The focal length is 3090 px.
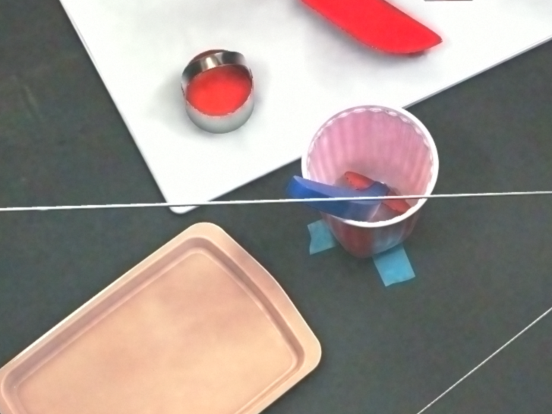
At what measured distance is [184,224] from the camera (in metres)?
2.346

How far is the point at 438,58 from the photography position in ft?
7.829

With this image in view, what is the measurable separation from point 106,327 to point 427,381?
0.797ft

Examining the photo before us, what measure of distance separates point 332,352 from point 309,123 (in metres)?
0.185

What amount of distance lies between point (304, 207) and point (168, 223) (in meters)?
0.103

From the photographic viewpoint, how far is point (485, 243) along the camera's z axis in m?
2.332

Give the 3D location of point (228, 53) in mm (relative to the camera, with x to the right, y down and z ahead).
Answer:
(-36, -115, 2314)

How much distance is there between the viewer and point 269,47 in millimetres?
2394

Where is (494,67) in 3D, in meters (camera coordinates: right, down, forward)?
(0.169, -0.107, 2.387)

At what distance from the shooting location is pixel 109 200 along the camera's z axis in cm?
235.6

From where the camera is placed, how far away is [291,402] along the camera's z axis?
2.289 metres

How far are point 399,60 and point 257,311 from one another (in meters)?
0.232

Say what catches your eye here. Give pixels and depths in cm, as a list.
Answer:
- silver metal container (226, 124): 235.3 cm
- flat tray (95, 377): 229.9 cm

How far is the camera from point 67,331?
2307 millimetres

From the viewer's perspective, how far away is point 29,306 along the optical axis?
2.325 m
